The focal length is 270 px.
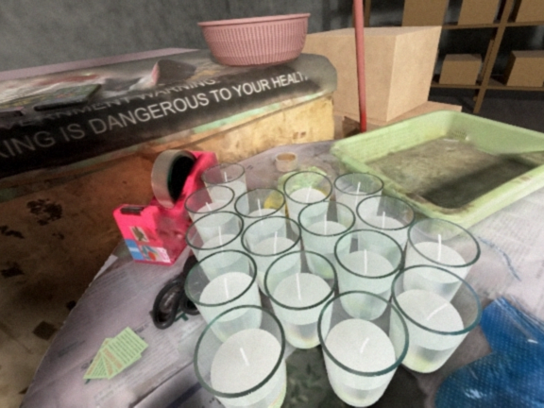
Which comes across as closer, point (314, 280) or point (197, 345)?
point (197, 345)

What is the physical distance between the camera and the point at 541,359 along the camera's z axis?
22.6 centimetres

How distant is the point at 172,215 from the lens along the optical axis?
40.8 centimetres

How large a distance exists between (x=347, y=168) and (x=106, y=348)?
44.3 centimetres

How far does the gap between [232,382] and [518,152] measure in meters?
0.650

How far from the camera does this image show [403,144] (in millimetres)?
609

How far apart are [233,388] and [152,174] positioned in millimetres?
320

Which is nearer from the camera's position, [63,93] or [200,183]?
[200,183]

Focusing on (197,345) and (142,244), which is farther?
(142,244)

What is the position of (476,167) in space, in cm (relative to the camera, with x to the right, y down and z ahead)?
(41.8, -7.4, 51.1)

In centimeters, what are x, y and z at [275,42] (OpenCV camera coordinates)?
(1.0, -35.4, 59.4)

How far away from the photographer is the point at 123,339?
319 millimetres

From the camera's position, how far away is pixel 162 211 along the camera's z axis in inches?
15.26

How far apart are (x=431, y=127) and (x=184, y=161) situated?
1.854ft

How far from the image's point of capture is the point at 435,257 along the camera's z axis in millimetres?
288

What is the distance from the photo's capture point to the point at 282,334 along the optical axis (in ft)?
0.695

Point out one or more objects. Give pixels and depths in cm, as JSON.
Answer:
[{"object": "glass candle", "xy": [251, 367], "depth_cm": 22.6}]

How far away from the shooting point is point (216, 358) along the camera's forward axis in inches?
9.30
